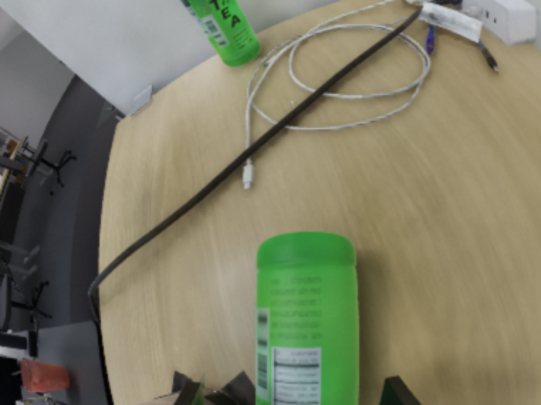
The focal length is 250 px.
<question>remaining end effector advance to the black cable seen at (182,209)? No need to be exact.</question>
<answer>13 cm</answer>
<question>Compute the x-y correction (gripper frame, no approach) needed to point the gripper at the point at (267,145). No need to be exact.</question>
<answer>left by 2 cm, up by 17 cm</answer>
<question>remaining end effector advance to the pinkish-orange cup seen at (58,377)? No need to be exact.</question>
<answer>15 cm</answer>
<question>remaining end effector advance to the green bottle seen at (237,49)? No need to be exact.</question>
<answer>19 cm</answer>
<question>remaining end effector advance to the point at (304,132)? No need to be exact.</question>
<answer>13 cm</answer>
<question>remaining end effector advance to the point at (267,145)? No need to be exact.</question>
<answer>14 cm</answer>
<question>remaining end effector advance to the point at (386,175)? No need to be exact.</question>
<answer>9 cm</answer>
